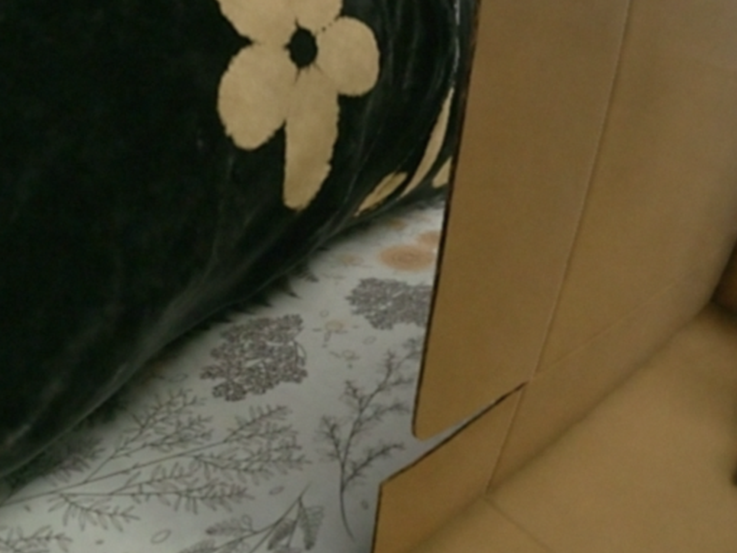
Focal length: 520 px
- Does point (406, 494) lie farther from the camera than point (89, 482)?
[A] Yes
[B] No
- B
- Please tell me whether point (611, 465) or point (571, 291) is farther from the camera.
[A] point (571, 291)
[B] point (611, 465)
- B
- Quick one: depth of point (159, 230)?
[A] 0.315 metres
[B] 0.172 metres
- B
